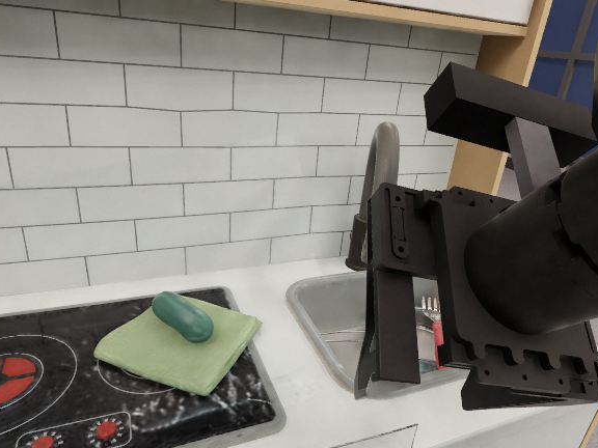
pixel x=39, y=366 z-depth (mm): 333
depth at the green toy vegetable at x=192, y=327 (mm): 348
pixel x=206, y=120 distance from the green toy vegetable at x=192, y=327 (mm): 203
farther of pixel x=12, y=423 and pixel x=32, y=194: pixel x=32, y=194
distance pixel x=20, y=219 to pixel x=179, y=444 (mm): 261
